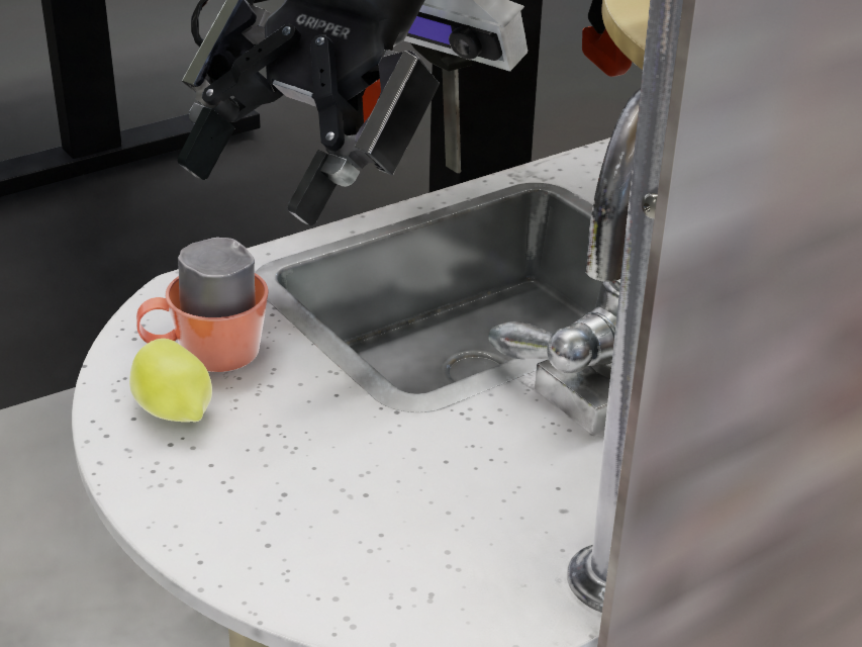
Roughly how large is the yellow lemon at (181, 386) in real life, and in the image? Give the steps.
Actual size ≈ 4.7 cm
Edges: (132, 362), (210, 401)
Apparent size = √((210 - 132)² + (401 - 362)²) = 87 px
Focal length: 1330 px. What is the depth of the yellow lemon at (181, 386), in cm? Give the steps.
Depth = focal length × actual size / apparent size = 1330 × 4.7 / 87 = 71.9 cm
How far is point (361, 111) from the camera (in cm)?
73.6
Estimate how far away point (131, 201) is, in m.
2.10
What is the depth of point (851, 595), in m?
0.71
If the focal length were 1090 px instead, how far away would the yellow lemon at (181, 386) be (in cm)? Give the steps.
Depth = focal length × actual size / apparent size = 1090 × 4.7 / 87 = 58.9 cm
